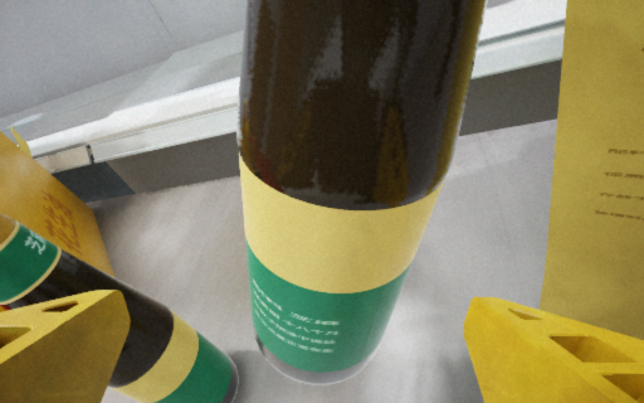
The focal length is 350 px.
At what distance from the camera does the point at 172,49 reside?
0.81 metres

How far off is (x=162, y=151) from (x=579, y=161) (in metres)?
0.56

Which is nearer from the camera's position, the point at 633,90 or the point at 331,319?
the point at 331,319

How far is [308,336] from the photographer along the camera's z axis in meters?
0.12

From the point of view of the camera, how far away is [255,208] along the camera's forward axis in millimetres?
95

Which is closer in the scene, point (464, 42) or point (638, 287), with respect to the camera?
point (464, 42)

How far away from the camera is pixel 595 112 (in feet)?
0.48

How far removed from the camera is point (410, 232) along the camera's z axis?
94 mm

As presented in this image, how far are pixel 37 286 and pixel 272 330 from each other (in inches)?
5.76

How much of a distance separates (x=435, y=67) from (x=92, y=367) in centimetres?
9.9

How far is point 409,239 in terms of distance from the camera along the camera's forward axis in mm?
97

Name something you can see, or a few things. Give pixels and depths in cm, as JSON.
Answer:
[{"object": "dark glass bottle", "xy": [312, 164], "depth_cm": 7.5}]

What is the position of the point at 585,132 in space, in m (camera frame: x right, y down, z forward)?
(0.117, -0.030, 0.155)

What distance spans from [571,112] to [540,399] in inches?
5.19

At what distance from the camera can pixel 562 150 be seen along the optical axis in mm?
166

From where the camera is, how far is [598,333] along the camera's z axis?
7.3cm

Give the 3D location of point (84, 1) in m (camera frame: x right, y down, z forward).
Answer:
(-0.520, -0.437, 0.763)

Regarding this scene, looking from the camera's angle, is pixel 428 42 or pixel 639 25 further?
pixel 639 25
